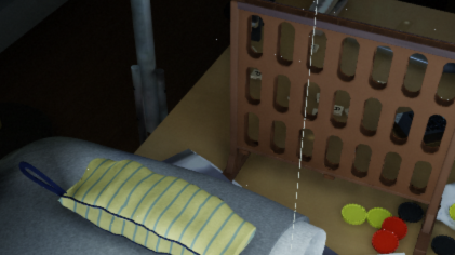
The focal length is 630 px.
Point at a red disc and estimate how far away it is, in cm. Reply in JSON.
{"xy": [388, 238], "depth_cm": 74.9}
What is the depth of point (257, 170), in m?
0.838
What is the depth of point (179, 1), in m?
2.639
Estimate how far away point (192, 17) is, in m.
2.551
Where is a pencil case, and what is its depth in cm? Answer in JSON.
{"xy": [202, 215], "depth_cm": 58.8}
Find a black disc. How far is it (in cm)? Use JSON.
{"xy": [415, 214], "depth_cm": 78.4}
